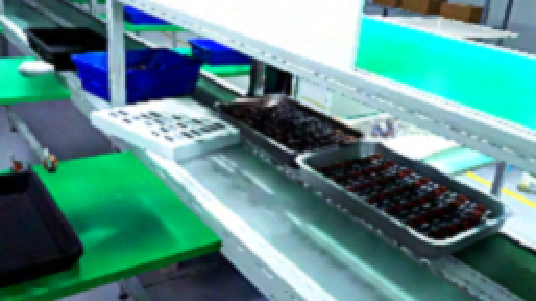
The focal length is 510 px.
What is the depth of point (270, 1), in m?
0.935
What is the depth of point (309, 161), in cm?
141.7
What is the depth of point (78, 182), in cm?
133.9
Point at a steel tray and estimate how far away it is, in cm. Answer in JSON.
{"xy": [409, 235], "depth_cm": 110.7}
